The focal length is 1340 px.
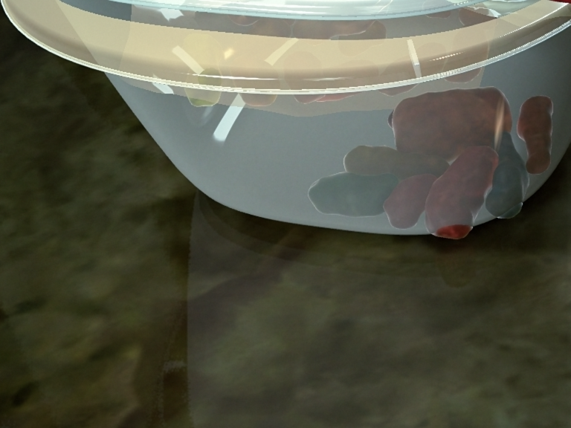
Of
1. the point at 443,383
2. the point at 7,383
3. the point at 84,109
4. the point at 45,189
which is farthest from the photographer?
the point at 84,109

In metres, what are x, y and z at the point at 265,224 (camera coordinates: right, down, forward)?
(-0.005, 0.003, 0.356)

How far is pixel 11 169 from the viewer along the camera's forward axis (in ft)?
1.294

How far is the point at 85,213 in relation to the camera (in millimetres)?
373

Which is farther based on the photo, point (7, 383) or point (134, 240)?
point (134, 240)

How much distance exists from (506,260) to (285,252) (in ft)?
0.188

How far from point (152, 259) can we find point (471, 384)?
0.317 ft

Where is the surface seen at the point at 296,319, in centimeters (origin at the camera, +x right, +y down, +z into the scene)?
(0.3, 2.6, 32.8)

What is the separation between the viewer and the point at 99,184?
38.2 centimetres

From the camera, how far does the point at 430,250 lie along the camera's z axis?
1.106 ft

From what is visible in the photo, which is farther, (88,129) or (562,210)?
(88,129)

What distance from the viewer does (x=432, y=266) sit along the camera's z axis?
333 mm

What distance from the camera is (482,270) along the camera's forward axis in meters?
0.329

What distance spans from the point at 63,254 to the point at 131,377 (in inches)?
2.09

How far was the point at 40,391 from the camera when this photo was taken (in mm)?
325

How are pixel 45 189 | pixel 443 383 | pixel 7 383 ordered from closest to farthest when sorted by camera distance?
1. pixel 443 383
2. pixel 7 383
3. pixel 45 189

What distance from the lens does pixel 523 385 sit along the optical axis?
300 mm

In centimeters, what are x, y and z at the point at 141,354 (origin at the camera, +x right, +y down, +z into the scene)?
(-3.5, 3.4, 32.8)

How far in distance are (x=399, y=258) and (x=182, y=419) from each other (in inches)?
2.74

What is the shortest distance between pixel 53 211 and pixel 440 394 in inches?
5.18

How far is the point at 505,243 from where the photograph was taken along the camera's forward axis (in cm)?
33.4

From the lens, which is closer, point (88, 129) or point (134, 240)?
point (134, 240)

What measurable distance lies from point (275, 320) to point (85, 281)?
0.056 m
